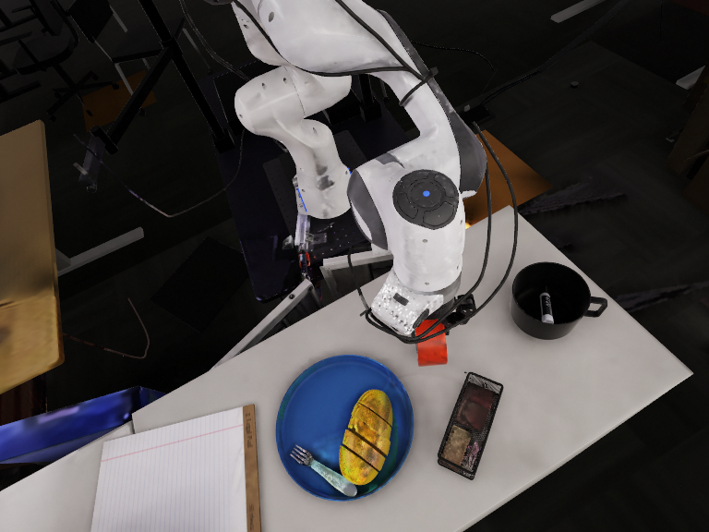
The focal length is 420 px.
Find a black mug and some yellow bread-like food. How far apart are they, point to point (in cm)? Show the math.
Black mug: at (574, 307), depth ≈ 78.1 cm
Yellow bread-like food: at (372, 409), depth ≈ 72.3 cm
Gap across the image ≈ 41.6 cm
Depth gap = 78.1 − 72.3 = 5.8 cm
Straight-line distance = √(gap across the image² + depth gap²) = √(41.6² + 5.8²) = 42.0 cm
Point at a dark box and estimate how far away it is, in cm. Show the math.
Pixel: (477, 402)
Edges: (467, 427), (482, 387)
Apparent span = √((482 − 467)² + (427 − 387)²) = 43 px
Actual span ≈ 7.5 cm
Depth = focal length × actual span ÷ apparent span = 420 × 7.5 ÷ 43 = 73.3 cm
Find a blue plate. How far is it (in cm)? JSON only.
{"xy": [321, 384], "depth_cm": 79.9}
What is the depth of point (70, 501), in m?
0.767
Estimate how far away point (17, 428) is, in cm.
87.9
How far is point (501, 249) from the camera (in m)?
0.898
